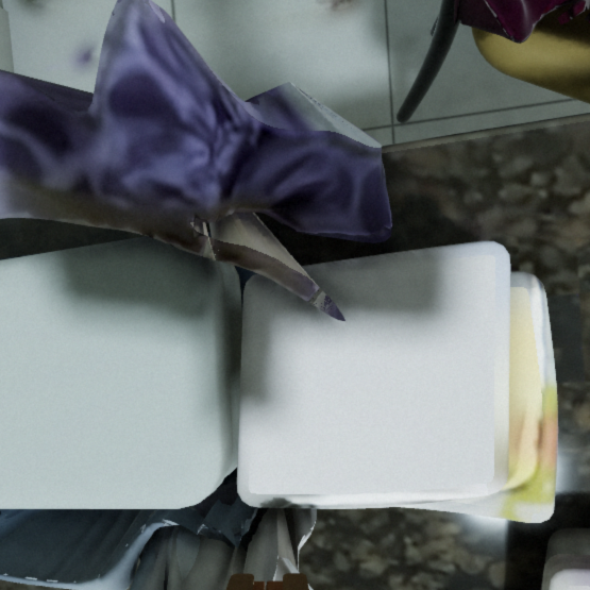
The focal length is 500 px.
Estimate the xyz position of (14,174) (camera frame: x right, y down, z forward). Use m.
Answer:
(-0.093, -0.039, 0.168)

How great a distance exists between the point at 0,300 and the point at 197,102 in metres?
0.116

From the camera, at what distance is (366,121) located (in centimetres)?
104.0

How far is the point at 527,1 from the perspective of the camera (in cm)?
42.1

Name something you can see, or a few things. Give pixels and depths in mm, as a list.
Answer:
- purple satin garment (84, 157): 161 mm

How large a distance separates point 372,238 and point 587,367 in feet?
0.488

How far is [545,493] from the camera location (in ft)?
0.611

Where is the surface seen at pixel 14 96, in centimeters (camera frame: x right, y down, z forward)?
(-9.5, -6.6, 17.4)

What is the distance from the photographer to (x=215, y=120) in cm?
16.8

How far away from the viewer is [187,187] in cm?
16.3

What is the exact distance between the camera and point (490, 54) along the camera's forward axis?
1.752ft

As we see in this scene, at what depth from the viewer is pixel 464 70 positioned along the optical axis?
1.005 meters

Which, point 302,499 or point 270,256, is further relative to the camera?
point 302,499

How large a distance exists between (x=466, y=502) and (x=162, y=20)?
0.207 metres

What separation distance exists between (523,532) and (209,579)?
16.6 cm

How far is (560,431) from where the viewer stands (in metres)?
0.250

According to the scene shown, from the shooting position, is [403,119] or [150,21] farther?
[403,119]

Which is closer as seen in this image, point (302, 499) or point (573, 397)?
point (302, 499)
